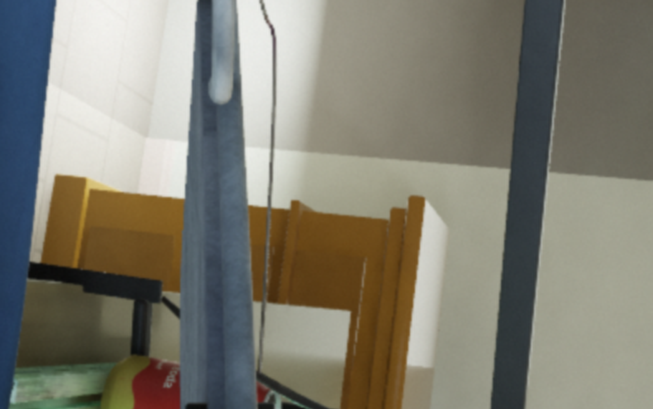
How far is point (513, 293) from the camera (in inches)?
30.60

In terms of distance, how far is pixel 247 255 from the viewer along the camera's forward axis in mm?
219

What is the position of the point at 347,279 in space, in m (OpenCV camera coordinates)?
(0.043, 0.155, 2.193)

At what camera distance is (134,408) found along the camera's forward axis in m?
0.719

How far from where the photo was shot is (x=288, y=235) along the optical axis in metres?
2.213

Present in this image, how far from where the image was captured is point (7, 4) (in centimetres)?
44.4

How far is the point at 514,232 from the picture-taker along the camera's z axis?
76.1 centimetres

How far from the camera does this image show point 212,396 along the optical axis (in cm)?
20.6

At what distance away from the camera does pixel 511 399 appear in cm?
80.7

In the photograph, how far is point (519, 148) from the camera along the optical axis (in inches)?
29.11
